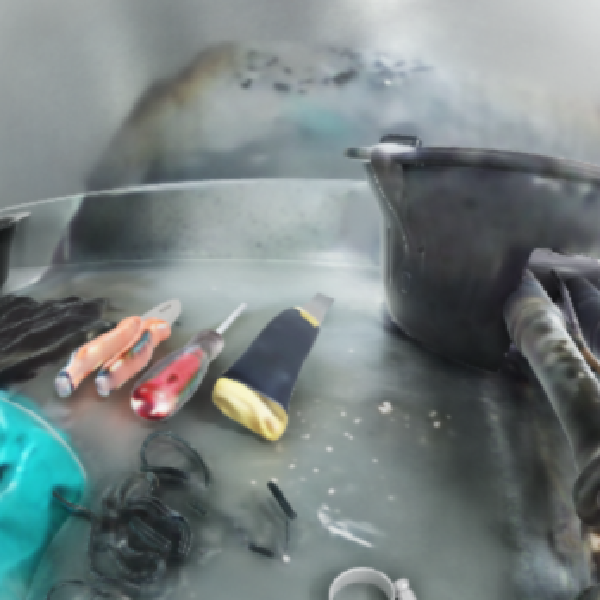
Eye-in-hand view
> is the orange handled pliers seen at [140, 333] closer than 20 cm to the camera
True or false?
false
> is pixel [121, 526] closer than 30 cm to the camera
True or false?
true
> is the black gas burner seen at [459, 271] closer than 40 cm to the camera
True or false?
true
> is pixel [254, 395] closer than 10 cm to the camera
True or false?
false
> is the screwdriver seen at [175, 371] closer than 20 cm to the camera
True or false?
false
> is the thin black scraps seen at [152, 504] closer than 10 cm to the camera
True or false?
false
> From the black gas burner seen at [459, 271], how far is pixel [409, 235]?
approximately 5 cm
